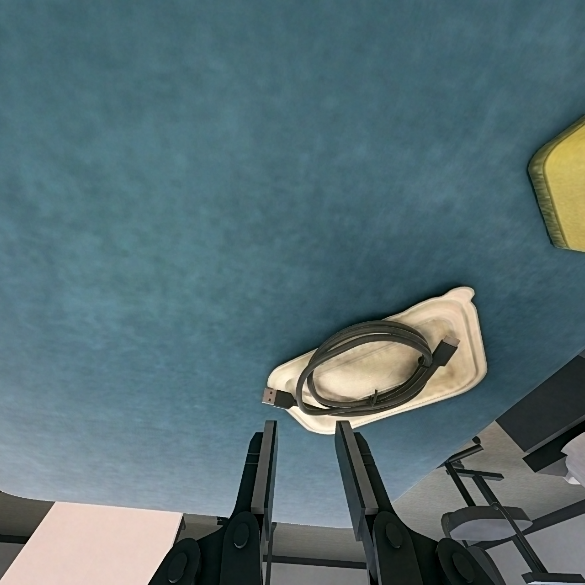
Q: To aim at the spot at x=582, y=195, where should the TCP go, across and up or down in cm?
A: Right: 13.4 cm / up: 13.2 cm.
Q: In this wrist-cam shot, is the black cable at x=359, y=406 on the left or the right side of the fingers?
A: Right.
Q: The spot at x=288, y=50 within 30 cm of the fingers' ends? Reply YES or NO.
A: YES.
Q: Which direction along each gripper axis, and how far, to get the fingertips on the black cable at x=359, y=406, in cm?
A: Right: 5.9 cm / down: 4.9 cm / forward: 6.6 cm.
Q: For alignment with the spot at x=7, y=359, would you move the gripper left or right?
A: Left.
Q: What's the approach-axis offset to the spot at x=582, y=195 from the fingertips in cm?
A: 2.2 cm.
